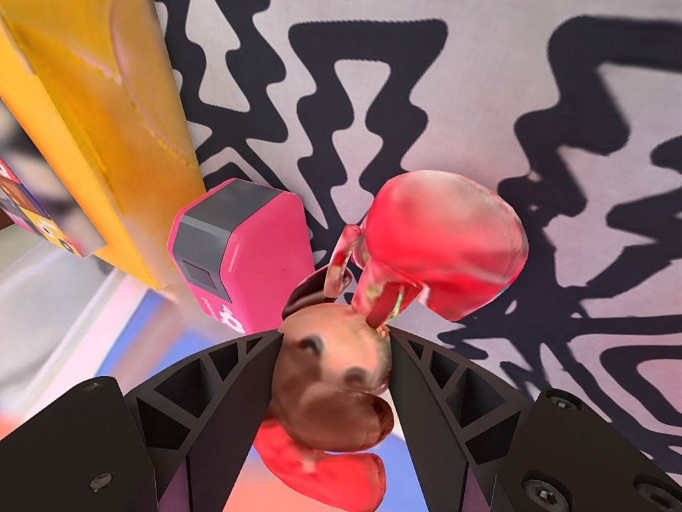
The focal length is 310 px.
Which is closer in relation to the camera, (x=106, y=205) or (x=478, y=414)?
(x=478, y=414)

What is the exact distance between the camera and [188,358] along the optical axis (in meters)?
0.083

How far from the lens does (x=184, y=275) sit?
0.173 meters

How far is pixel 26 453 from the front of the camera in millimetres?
44

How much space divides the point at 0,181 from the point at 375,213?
0.233 meters

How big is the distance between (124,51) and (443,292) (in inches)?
6.97

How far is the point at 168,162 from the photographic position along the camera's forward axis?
188mm

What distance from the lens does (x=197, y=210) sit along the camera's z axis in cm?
16.3

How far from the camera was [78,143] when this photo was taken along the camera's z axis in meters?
0.144

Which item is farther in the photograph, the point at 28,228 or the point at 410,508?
the point at 28,228

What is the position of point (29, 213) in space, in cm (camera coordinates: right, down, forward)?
(-20.3, -2.8, 20.2)

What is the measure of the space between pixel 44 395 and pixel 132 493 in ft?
0.912

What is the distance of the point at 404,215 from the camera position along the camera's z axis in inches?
3.69

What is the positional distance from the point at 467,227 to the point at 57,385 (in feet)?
0.992

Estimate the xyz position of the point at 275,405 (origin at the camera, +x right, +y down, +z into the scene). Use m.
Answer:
(-0.021, 0.049, 0.101)

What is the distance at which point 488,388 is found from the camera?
0.251 ft

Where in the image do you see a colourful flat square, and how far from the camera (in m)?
(40, 190), 0.176 m

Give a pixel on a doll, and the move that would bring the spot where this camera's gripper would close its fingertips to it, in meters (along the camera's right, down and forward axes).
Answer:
(404,241), offset (0.022, -0.037, -0.026)

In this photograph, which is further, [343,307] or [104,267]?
[104,267]
